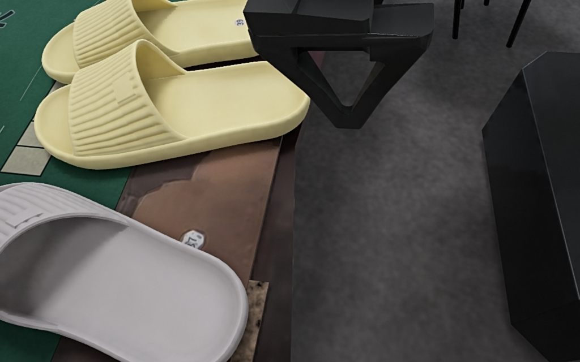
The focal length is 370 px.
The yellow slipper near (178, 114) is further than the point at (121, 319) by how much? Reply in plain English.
by 9.4 cm
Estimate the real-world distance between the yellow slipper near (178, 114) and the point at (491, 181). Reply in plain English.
Straight line: 78.5 cm.
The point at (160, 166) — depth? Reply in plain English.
Around 34.7 cm.
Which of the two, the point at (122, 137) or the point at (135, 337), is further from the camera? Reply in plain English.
That would be the point at (122, 137).
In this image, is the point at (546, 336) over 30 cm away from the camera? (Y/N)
Y.
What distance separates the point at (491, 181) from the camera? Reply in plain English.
Maybe 87.9 cm.
